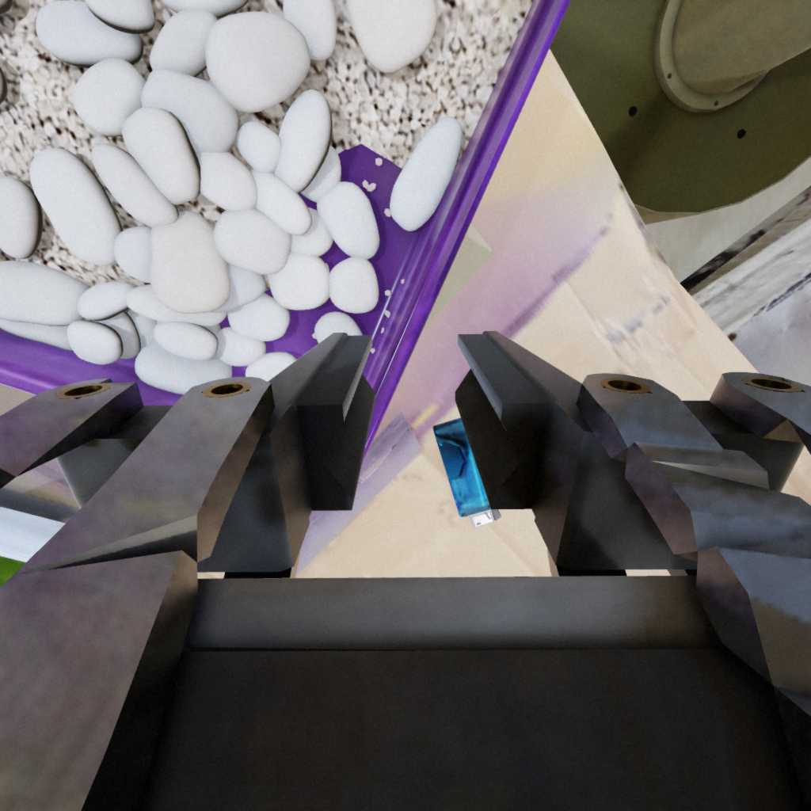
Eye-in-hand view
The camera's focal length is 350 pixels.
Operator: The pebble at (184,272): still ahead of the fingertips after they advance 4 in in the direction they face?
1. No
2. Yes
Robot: 1.
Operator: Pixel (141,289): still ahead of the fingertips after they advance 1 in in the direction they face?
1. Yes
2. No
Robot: 1.
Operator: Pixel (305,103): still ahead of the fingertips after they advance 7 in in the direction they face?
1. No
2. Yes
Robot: 1.
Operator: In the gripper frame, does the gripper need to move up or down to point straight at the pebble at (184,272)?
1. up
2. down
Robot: 1.
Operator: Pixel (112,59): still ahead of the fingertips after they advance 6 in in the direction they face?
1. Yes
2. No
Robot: 2.
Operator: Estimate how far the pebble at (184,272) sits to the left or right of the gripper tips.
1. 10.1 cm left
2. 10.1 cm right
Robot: 1.
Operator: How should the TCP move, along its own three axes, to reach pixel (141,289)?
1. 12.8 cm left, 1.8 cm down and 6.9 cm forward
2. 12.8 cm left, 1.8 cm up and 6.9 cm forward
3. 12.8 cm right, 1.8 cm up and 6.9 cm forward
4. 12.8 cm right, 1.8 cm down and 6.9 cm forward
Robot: 2.
